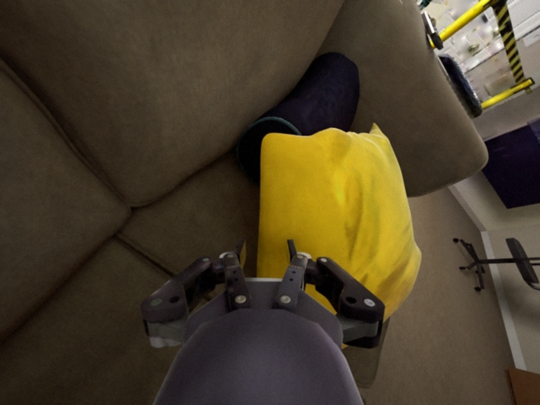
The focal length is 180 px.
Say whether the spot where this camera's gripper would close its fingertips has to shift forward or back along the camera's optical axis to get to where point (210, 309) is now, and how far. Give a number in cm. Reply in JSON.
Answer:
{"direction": "back", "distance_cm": 10.1}

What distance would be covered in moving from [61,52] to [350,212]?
271 millimetres

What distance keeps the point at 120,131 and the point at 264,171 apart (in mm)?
131

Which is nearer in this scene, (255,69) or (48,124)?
(48,124)

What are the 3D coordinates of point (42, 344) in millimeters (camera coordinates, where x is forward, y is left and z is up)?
(172, 215, -134)

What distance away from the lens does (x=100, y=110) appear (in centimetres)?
13.2

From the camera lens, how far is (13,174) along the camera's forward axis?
103 mm

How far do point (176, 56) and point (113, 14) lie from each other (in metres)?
0.036

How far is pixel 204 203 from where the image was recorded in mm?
286

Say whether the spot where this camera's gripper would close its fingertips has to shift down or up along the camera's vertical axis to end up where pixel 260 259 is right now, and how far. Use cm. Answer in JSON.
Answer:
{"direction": "down", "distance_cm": 2.5}

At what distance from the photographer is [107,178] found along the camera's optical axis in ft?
0.607

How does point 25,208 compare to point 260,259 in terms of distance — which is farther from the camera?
point 260,259

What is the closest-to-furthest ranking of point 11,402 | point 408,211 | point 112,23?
point 112,23 → point 11,402 → point 408,211

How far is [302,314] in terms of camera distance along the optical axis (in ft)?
0.326

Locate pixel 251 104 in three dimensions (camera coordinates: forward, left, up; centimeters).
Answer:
(23.8, 2.5, 12.8)

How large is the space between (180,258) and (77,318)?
0.108 m

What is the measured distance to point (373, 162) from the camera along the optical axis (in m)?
0.262

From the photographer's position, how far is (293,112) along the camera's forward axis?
235mm

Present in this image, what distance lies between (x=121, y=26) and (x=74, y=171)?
0.363 feet

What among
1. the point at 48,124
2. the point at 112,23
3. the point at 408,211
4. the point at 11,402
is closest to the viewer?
the point at 112,23

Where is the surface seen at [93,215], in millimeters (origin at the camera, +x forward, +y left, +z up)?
(167, 163, -12)

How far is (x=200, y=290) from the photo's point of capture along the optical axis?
0.146 metres

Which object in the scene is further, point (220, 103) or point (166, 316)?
point (220, 103)

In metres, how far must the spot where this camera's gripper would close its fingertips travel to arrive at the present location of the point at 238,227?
0.108

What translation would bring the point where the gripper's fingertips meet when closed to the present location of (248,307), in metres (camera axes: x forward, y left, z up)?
(-0.105, 0.008, -0.008)

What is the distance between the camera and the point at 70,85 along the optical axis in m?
0.118

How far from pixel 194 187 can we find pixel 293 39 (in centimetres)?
24.2
